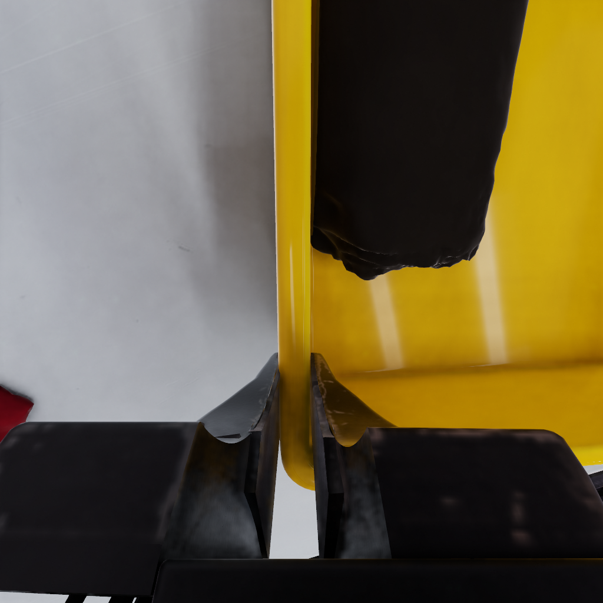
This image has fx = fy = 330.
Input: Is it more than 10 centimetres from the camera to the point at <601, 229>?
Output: yes
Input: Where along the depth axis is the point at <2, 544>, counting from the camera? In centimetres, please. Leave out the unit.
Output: 2.7
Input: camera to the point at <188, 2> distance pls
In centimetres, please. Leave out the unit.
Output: 15.5
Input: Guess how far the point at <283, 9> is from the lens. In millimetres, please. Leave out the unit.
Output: 91
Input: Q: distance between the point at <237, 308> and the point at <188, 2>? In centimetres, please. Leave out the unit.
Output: 15.2
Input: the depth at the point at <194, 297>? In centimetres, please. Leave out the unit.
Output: 19.3
